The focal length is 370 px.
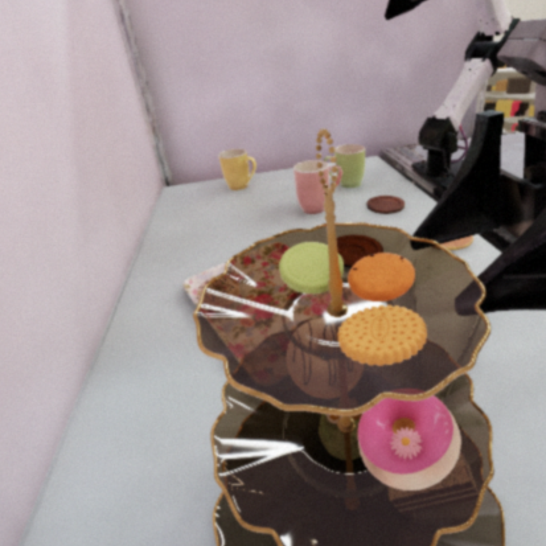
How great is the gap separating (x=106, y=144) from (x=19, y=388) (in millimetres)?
501

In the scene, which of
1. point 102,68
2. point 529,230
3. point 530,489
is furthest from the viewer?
point 102,68

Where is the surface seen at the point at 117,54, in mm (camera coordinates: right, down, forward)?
(-384, -546, 887)

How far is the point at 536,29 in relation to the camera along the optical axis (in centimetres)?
18.9

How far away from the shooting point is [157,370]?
1.828 feet

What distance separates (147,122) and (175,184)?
213 millimetres

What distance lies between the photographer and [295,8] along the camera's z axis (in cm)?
96.3

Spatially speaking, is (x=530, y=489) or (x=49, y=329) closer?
(x=530, y=489)

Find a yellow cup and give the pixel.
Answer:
[233,167]

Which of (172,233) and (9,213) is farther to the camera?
(172,233)

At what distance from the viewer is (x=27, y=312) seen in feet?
1.473

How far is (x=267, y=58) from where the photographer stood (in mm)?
1031

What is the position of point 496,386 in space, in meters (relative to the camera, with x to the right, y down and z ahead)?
(0.273, 0.133, 0.455)

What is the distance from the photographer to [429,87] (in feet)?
3.704

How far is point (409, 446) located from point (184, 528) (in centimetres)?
25.4

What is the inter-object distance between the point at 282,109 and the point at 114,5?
51.5cm

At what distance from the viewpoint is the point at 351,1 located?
0.966 m

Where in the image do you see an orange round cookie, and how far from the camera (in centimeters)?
(377,275), 24.9 centimeters

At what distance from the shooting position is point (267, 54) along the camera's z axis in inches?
40.34
